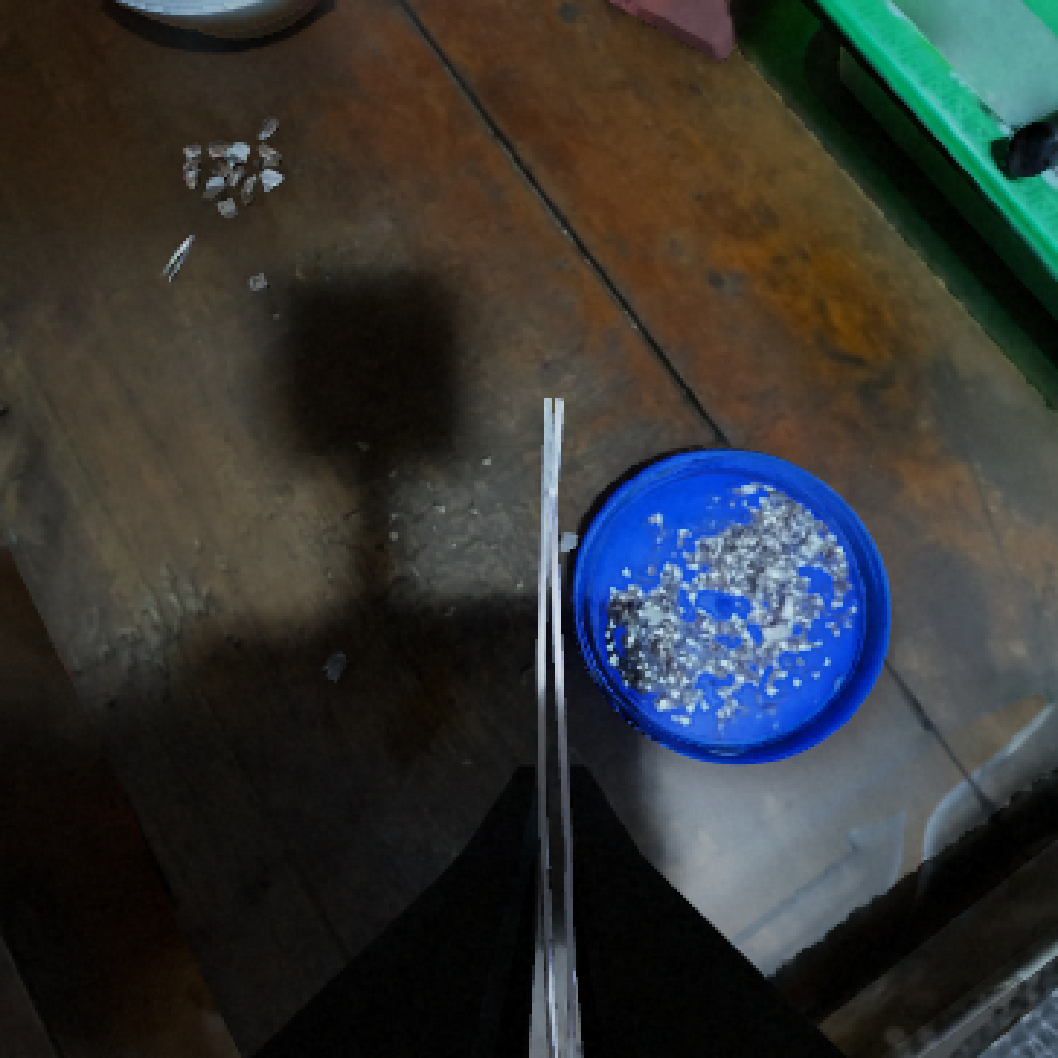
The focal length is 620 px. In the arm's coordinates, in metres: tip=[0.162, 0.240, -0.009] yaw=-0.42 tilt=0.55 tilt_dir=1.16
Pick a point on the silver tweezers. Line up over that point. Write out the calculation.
Silver tweezers: pixel (547, 495)
Spot straight below the gripper: (556, 751)
Gap right in the picture ~ 0.000 m
Gap up in the picture ~ 0.054 m
Picture right, in the arm's axes = (cos(yaw), sin(yaw)) = (cos(-0.42), sin(-0.42)) = (0.913, -0.408)
Picture up, in the arm's axes = (-sin(yaw), cos(yaw)) = (0.408, 0.913)
Move = gap right * picture right + gap up * picture up = 0.000 * (0.913, -0.408) + 0.054 * (0.408, 0.913) = (0.022, 0.049) m
Target = tip + move = (0.162, 0.240) + (0.022, 0.049) = (0.184, 0.289) m
Length of the move = sqrt(0.022**2 + 0.049**2) = 0.054 m
Lined up before the move (within 0.02 m)? 0.054 >= 0.02, so no
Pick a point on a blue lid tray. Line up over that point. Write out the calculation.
Blue lid tray: pixel (701, 481)
Spot straight below the gripper: (556, 751)
Gap right in the picture ~ 0.044 m
Gap up in the picture ~ 0.074 m
Picture right, in the arm's axes = (cos(yaw), sin(yaw)) = (cos(-0.42), sin(-0.42)) = (0.913, -0.408)
Picture up, in the arm's axes = (-sin(yaw), cos(yaw)) = (0.408, 0.913)
Move = gap right * picture right + gap up * picture up = 0.044 * (0.913, -0.408) + 0.074 * (0.408, 0.913) = (0.070, 0.050) m
Target = tip + move = (0.162, 0.240) + (0.070, 0.050) = (0.232, 0.290) m
Length of the move = sqrt(0.070**2 + 0.050**2) = 0.086 m
Lined up before the move (within 0.02 m)? 0.086 >= 0.02, so no
